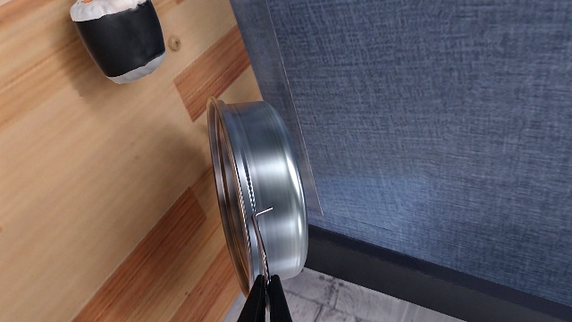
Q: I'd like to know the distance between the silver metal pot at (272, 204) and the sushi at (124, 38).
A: 88 mm
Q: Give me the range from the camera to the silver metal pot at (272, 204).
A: 166 mm
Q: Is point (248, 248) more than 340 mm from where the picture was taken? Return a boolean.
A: false
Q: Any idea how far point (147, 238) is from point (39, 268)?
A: 58 mm
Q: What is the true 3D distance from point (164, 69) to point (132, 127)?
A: 36 mm
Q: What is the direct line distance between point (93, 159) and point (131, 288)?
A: 77 mm
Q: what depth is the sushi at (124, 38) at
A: 166 mm
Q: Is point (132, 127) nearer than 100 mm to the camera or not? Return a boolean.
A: false
